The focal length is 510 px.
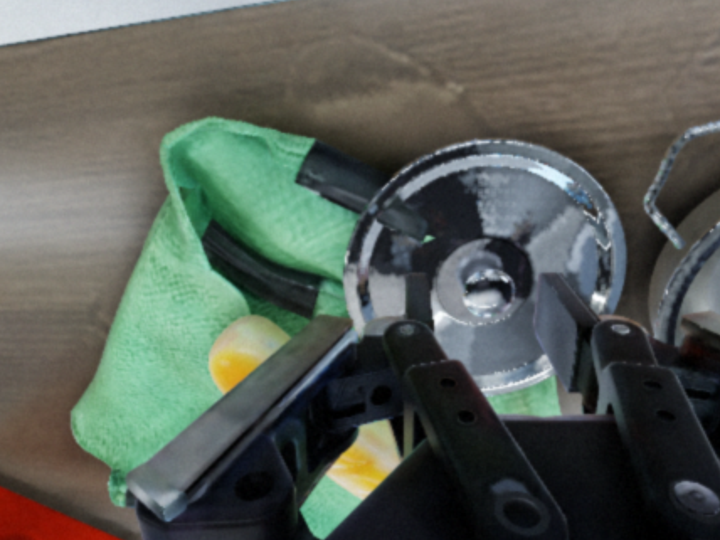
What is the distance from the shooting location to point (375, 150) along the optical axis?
0.584 ft

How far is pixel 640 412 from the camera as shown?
0.276ft

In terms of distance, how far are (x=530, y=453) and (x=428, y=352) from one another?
0.033 m

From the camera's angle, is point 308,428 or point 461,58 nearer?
point 308,428

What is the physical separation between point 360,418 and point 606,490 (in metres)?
0.059

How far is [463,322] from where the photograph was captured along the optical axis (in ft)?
0.597

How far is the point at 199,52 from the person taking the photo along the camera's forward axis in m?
0.177

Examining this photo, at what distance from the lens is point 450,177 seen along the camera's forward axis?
0.164 m

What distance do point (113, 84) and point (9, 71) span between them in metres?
0.042

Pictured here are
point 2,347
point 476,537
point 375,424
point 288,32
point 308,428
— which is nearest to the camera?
point 476,537

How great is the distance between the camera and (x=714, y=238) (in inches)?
5.40

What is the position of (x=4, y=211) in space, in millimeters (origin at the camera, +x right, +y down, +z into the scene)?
(-149, -25, 220)

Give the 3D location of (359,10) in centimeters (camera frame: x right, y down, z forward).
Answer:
(0.0, -8.2, 16.2)

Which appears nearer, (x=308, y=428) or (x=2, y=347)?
(x=308, y=428)

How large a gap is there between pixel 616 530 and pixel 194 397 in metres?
0.191

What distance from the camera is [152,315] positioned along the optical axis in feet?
0.651

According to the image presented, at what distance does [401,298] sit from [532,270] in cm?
4.6

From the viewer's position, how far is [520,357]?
0.189 metres

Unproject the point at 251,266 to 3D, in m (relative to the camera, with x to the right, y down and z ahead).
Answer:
(-0.041, -0.001, 0.194)

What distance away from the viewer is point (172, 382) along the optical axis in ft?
0.721

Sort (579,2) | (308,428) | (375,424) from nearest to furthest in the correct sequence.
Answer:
(308,428), (579,2), (375,424)

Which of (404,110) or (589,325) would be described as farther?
(404,110)

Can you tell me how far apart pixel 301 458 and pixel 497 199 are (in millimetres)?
104
